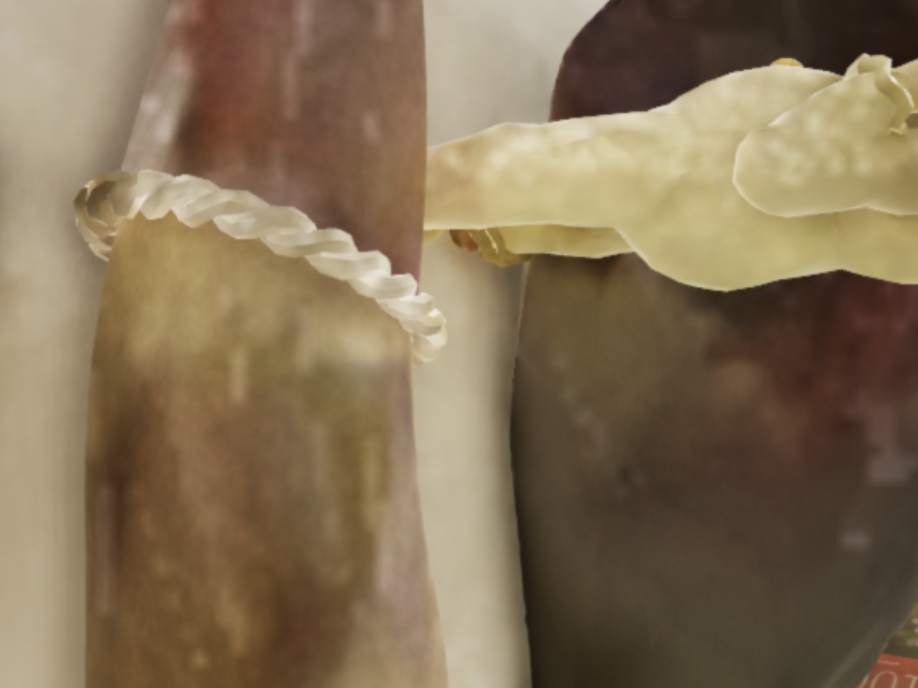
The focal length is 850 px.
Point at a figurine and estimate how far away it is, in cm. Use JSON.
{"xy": [844, 152], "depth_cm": 11.7}
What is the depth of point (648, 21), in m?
0.21
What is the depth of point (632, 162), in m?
0.15
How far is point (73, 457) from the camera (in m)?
0.15
